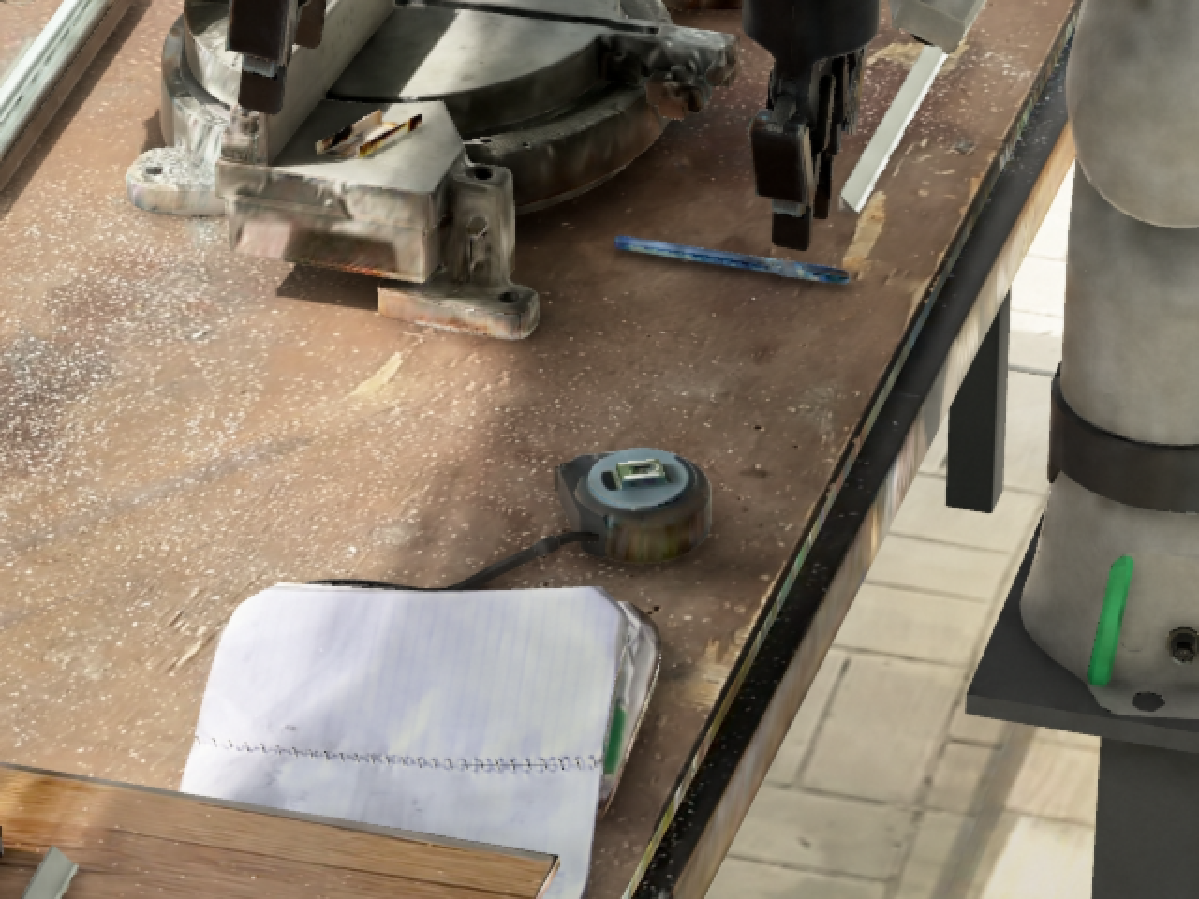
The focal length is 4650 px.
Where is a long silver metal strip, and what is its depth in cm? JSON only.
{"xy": [922, 79], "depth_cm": 282.5}
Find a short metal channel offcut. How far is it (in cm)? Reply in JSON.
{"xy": [373, 130], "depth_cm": 260.9}
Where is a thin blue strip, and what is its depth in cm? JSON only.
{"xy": [733, 259], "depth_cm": 263.8}
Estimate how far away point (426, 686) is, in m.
2.276
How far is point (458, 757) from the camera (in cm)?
222.2
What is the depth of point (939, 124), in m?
2.787
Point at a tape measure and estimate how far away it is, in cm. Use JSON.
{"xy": [645, 512], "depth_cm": 237.4}
